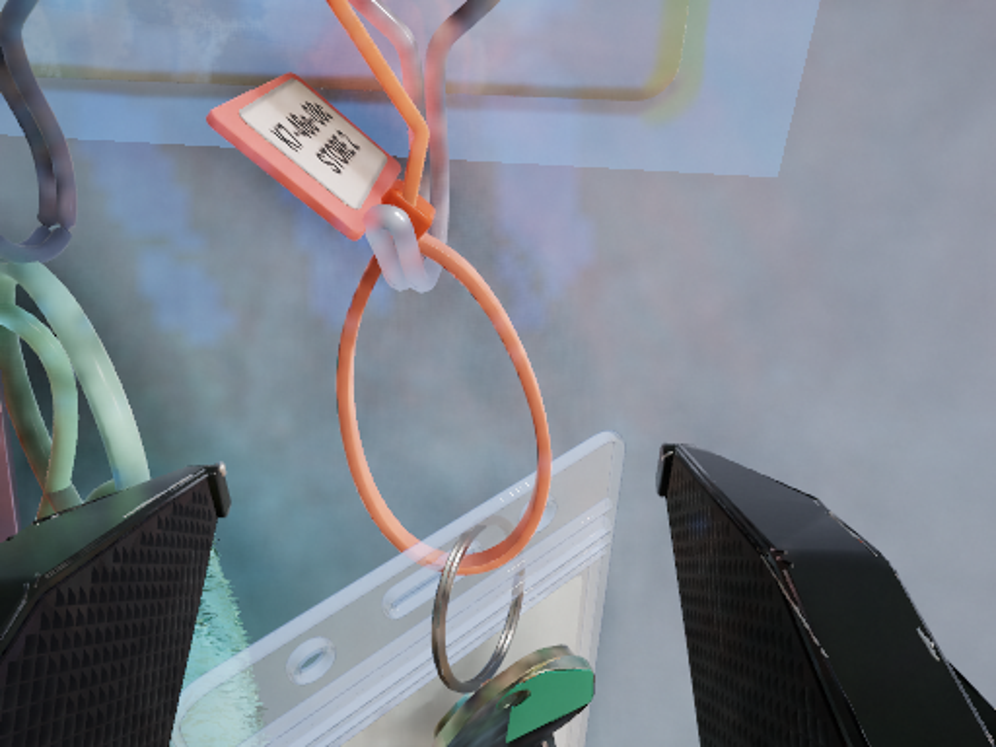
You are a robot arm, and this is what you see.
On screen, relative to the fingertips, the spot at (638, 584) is lower.
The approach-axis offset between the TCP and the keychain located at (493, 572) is 0.4 inches.
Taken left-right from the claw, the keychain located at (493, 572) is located 0.2 inches right.
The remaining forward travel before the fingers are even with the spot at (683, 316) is 0.9 inches.
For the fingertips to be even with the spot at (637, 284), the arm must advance 1.0 inches.
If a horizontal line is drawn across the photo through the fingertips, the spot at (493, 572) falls below it.
